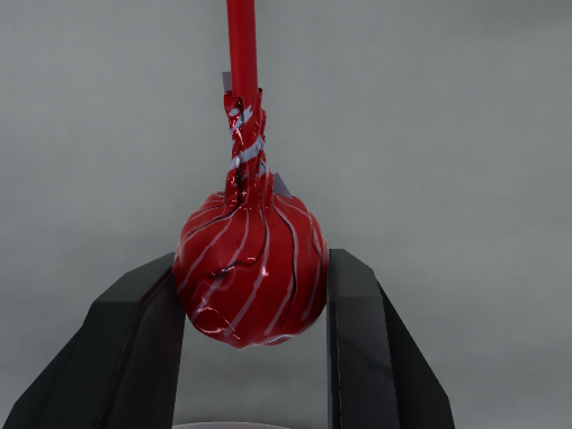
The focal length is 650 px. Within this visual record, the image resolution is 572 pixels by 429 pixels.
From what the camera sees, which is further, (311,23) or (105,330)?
(311,23)

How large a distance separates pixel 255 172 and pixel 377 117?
5.6 cm

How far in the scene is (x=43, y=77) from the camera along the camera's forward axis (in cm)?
14.6

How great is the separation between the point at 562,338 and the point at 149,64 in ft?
0.55

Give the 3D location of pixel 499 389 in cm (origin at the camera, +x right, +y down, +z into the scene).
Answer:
(8.6, 7.0, 25.8)

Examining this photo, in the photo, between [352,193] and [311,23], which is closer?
[311,23]

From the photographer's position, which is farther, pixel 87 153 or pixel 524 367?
pixel 524 367

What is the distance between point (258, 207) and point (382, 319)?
2.8 cm

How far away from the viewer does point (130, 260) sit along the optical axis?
0.20 m

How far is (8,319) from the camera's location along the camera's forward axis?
0.779ft

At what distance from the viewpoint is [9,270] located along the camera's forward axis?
0.693 feet

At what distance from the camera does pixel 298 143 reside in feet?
0.51

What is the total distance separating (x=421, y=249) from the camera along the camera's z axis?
0.19 m

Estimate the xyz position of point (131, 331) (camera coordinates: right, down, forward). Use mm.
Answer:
(-20, 15, 86)

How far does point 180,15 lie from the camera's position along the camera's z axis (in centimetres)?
13.0

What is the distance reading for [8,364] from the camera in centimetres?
26.8

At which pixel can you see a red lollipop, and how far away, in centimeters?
(249, 294), 9.9 centimeters

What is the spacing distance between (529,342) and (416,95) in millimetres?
125
